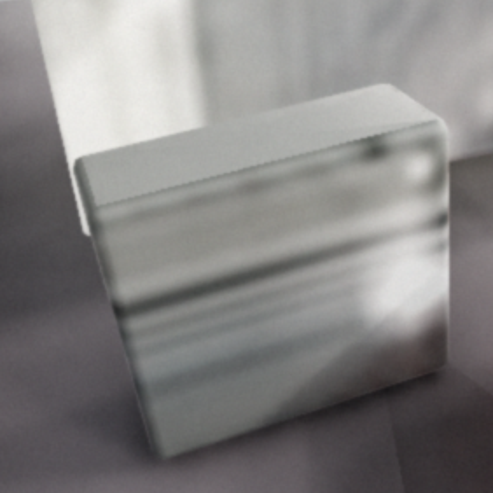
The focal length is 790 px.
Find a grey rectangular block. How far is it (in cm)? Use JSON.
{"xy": [212, 313], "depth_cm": 19.5}
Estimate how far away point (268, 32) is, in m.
0.248
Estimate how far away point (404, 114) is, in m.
0.198
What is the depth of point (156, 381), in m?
0.200
